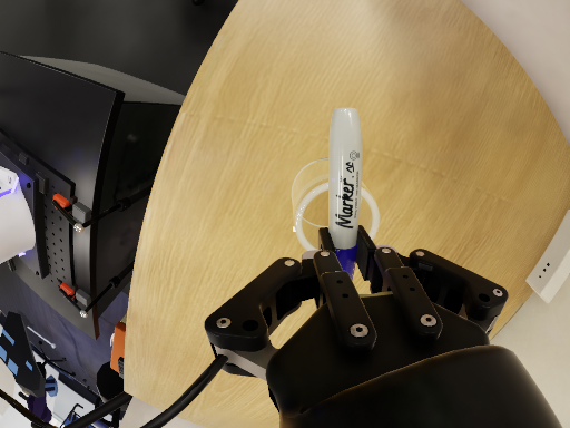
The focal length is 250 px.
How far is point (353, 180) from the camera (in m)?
0.136
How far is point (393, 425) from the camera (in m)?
0.028
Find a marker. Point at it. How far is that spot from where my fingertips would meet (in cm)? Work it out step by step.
Where the fingertips would meet: at (340, 238), depth: about 17.0 cm
Marker: at (344, 169), depth: about 13.4 cm
Ahead = object depth - fingertip depth = 13.4 - 17.0 = -3.6 cm
Right of the fingertips: about -0.5 cm
Down from the fingertips: about -4.2 cm
Distance = sqrt(ahead^2 + right^2 + down^2) = sqrt((-3.6)^2 + (-0.5)^2 + (-4.2)^2) = 5.6 cm
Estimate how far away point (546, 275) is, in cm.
27.0
